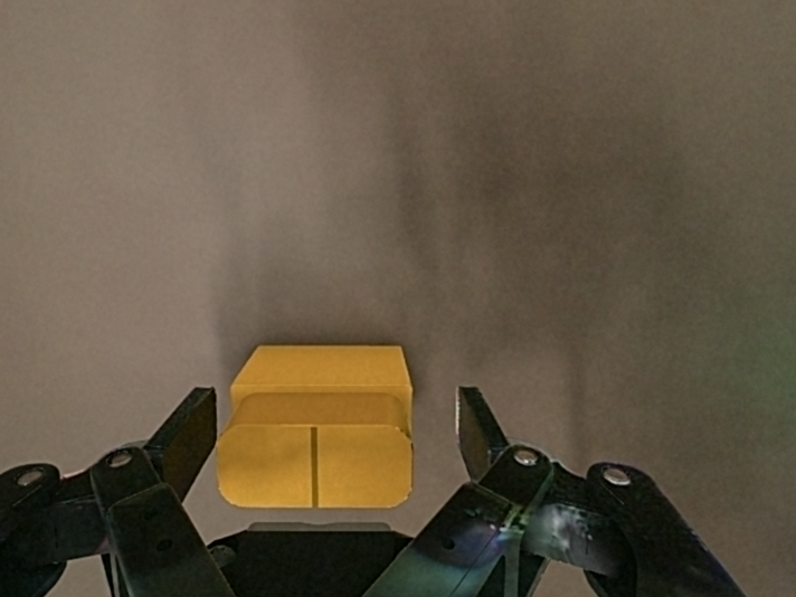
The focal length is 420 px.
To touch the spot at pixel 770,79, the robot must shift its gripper 16.7 cm to the right, 12.2 cm up and 2.0 cm forward.
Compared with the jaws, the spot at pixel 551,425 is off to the right.
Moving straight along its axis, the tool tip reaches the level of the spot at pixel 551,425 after 2.0 cm.
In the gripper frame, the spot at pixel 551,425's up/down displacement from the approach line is 2.3 cm down.
